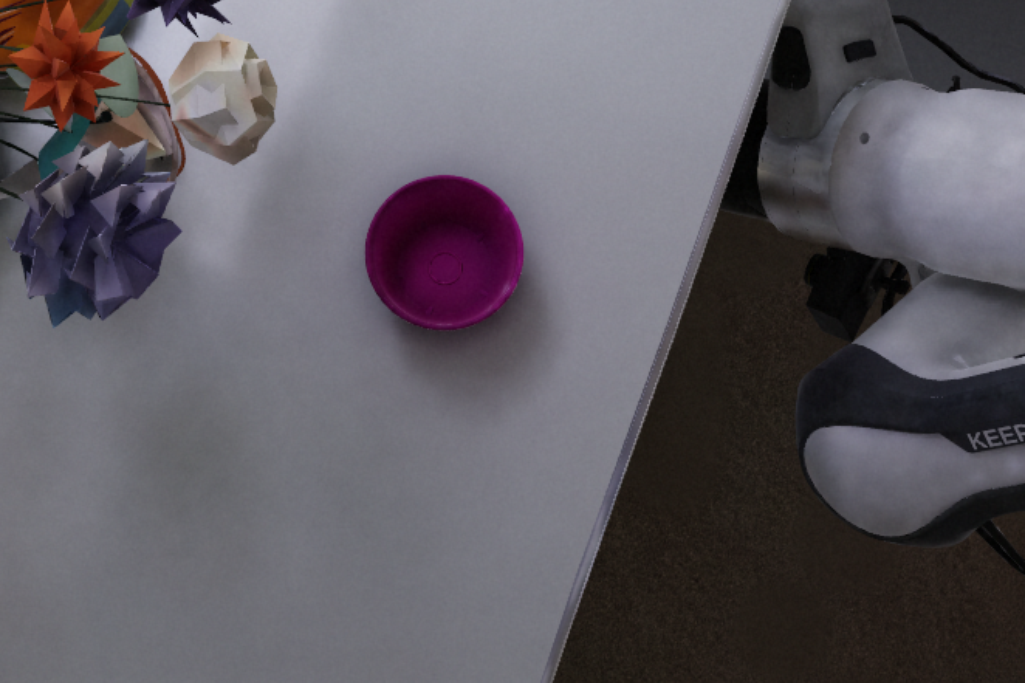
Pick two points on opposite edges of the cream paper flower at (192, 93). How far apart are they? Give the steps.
Physical size ≈ 3.3 cm
Edges: (176, 126), (224, 34)
Size in the image = sqrt((224 - 176)^2 + (126 - 34)^2) = 104 px
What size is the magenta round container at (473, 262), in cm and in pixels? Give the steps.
Physical size ≈ 5.9 cm
Edges: (365, 253), (522, 253)
Size in the image = 522 - 365 = 157 px
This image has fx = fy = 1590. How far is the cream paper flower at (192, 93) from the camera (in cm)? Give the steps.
Depth = focal length * physical size / size in the image = 1590 * 3.3 / 104 = 50.5 cm
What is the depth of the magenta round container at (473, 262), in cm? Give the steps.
Depth = focal length * physical size / size in the image = 1590 * 5.9 / 157 = 59.8 cm
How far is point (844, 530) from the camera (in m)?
1.660
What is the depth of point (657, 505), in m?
1.669
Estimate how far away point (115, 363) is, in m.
0.625
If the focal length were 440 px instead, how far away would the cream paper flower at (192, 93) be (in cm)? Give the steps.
Depth = focal length * physical size / size in the image = 440 * 3.3 / 104 = 14.0 cm
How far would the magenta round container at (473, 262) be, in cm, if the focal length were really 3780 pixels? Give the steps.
Depth = focal length * physical size / size in the image = 3780 * 5.9 / 157 = 142.1 cm
